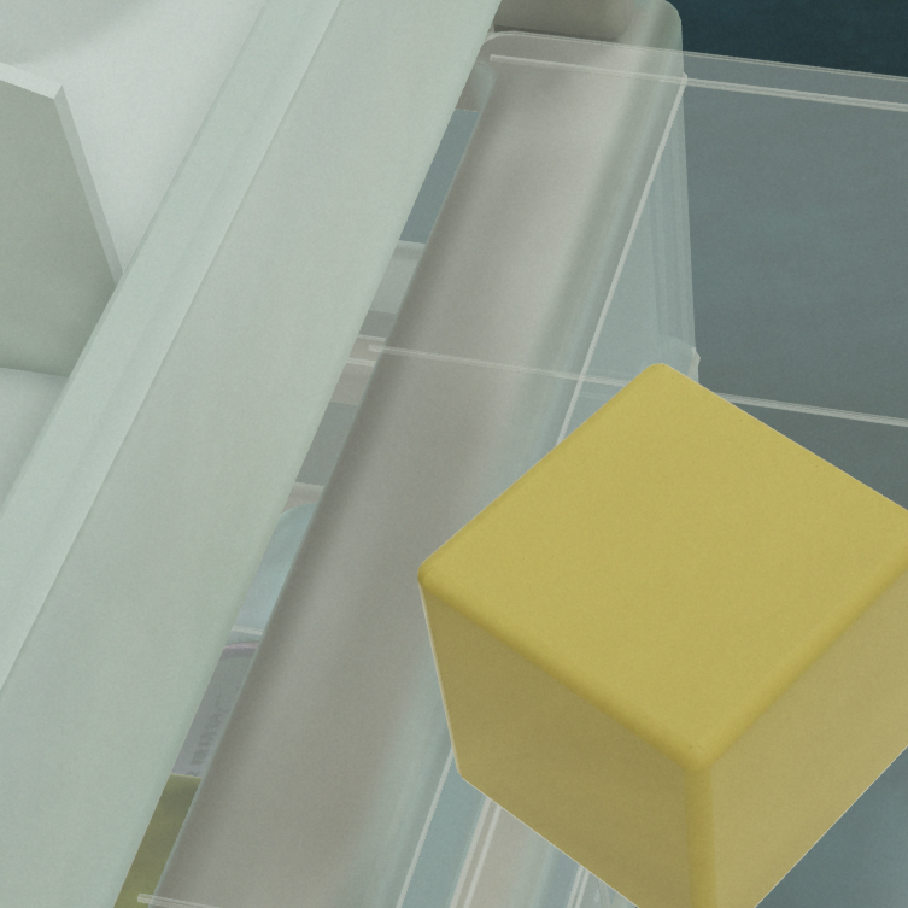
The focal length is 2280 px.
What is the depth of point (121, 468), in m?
0.140
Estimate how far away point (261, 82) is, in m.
0.156
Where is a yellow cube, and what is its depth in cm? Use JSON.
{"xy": [668, 696], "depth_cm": 19.0}
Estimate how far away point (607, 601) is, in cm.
19.6
